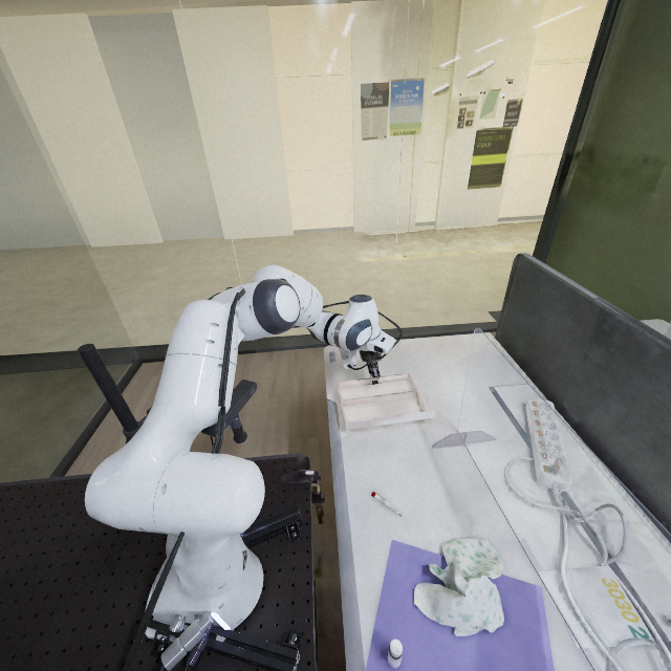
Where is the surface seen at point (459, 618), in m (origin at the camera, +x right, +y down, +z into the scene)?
(0.236, 0.536, 0.621)

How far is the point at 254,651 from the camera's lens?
57.4 centimetres

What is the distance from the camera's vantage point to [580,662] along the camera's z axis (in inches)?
23.46

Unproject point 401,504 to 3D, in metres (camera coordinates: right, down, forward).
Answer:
(0.171, 0.441, 0.852)

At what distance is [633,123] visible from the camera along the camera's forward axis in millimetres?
1604

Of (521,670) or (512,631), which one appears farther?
(512,631)

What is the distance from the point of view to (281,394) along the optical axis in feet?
7.401

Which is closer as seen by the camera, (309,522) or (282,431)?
(309,522)

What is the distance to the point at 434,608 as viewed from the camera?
65.1 cm

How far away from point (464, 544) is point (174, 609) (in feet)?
1.988

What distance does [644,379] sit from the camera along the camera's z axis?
78.0 centimetres

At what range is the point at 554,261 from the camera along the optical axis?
87.41 inches

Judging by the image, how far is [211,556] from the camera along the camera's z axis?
499 mm

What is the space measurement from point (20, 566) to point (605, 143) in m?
2.852

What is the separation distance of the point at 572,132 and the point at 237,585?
2643 mm

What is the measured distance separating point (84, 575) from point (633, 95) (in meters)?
2.757

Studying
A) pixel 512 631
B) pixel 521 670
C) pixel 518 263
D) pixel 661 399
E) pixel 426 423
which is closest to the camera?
pixel 521 670
